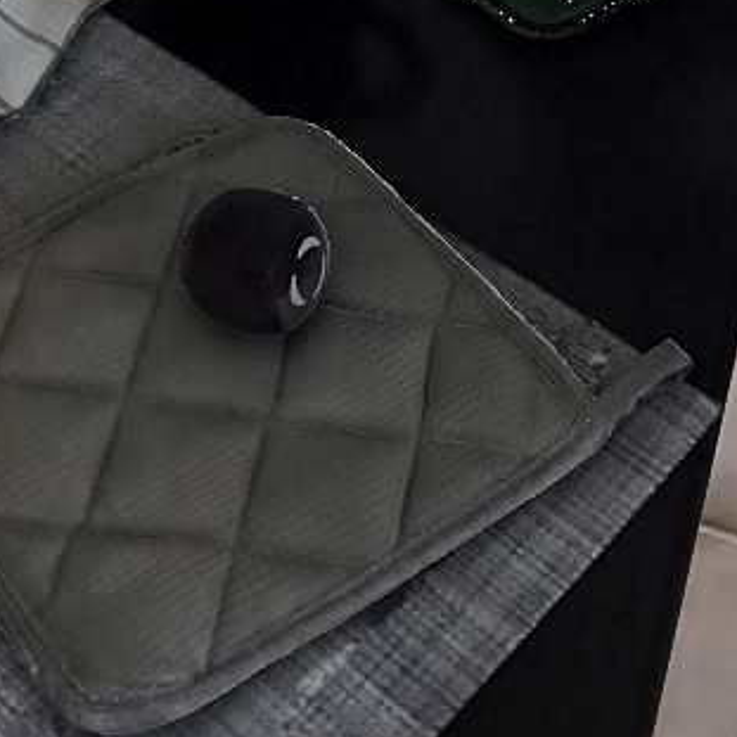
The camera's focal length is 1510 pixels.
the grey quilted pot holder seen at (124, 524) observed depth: 51.3 centimetres
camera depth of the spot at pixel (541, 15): 66.1 centimetres
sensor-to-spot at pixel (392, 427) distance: 53.5 centimetres
